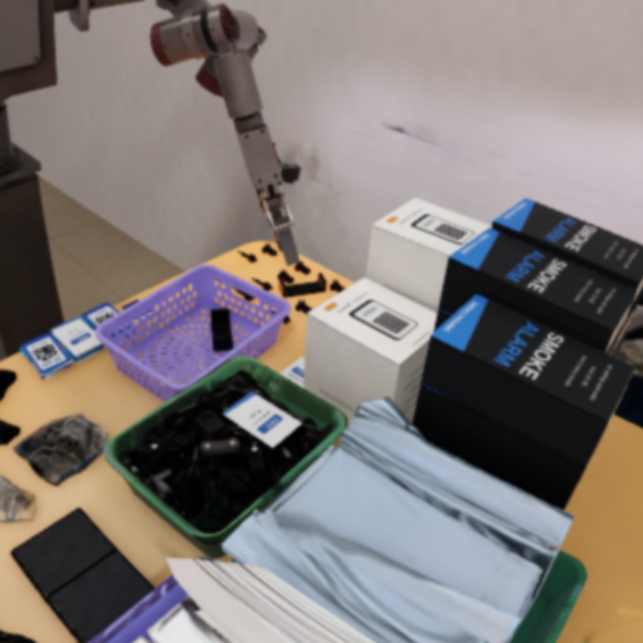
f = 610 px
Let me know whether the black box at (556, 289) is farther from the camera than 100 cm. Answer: No.
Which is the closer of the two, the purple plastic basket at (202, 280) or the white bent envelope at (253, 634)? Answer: The white bent envelope.
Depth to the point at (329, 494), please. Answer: 55.9 cm.
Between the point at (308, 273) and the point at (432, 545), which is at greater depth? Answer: The point at (308, 273).
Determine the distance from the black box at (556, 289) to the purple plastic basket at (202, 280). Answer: 56.4 cm.
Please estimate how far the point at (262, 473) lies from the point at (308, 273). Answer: 49.3 cm.
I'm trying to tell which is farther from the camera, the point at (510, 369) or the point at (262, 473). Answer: The point at (262, 473).
